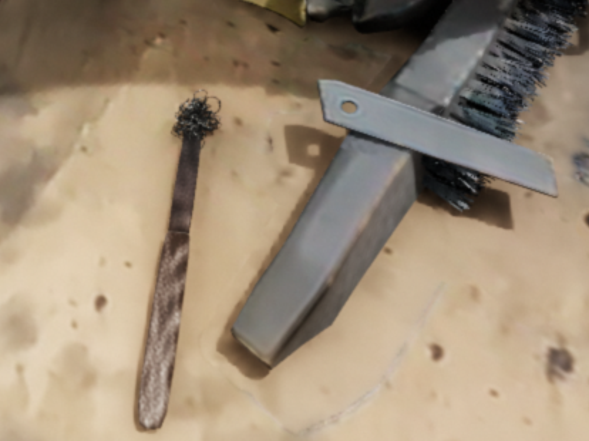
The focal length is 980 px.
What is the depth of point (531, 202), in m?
0.361
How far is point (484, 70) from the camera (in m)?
0.360
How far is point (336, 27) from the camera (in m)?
0.400
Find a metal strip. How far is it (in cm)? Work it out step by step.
Pixel: (400, 125)
Endpoints: (320, 97), (556, 175)
Size in the image = √((556 − 320)² + (175 − 97)²) = 249 px
Actual size ≈ 8.5 cm
Depth = focal length × actual size ÷ size in the image = 980 × 8.5 ÷ 249 = 33.5 cm
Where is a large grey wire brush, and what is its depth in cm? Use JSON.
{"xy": [363, 181], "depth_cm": 33.2}
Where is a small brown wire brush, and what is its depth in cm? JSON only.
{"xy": [157, 394], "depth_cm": 31.1}
